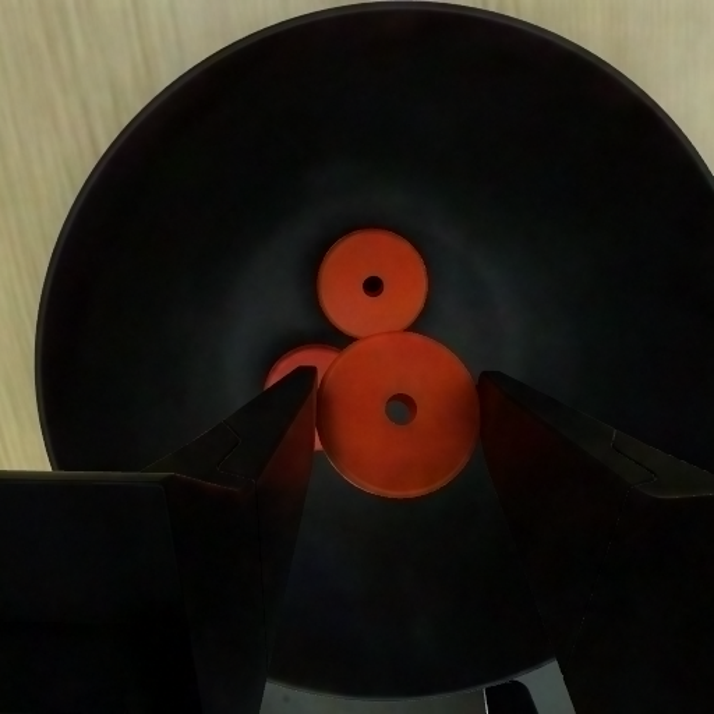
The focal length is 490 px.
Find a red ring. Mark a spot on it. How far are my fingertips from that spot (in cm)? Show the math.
Where the fingertips would meet: at (391, 390), depth ≈ 11.2 cm
Red ring: at (342, 428), depth ≈ 10.6 cm
Ahead = object depth − fingertip depth = 10.6 − 11.2 = -0.6 cm
Right of the fingertips ≈ -1.1 cm
Down from the fingertips ≈ 0.8 cm
Total distance = √(ahead² + right² + down²) = √((-0.6)² + (-1.1)² + 0.8²) = 1.5 cm
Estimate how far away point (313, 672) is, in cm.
13.8
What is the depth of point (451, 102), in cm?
13.1
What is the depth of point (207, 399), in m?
0.171
